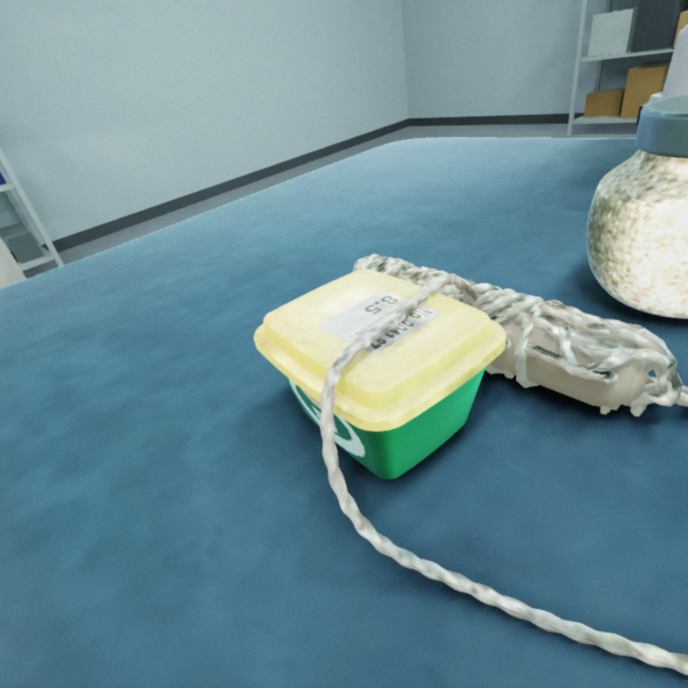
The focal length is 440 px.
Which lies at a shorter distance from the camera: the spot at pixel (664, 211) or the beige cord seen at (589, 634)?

The beige cord seen at (589, 634)

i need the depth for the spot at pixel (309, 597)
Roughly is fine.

14cm

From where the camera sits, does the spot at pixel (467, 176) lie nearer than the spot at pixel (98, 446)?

No

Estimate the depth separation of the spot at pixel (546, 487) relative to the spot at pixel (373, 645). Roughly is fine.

3cm

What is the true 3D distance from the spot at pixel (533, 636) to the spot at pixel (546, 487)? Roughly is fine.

5cm

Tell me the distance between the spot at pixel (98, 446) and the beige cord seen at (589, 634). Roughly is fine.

22cm

